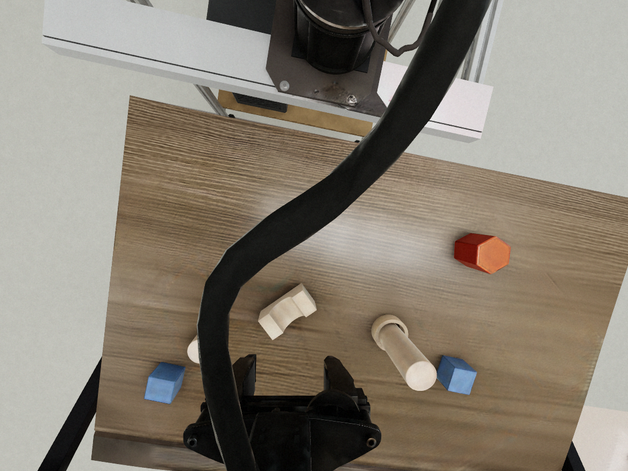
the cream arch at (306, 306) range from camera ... 28.2 centimeters
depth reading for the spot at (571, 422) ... 35.9 centimeters
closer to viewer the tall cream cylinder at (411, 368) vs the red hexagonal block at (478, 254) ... The tall cream cylinder
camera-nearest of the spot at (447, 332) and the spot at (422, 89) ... The spot at (422, 89)
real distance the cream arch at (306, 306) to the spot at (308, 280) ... 3.7 centimeters
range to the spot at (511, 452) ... 35.7 centimeters
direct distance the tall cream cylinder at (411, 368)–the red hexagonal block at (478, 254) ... 14.3 centimeters
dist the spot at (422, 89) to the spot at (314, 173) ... 27.4 centimeters
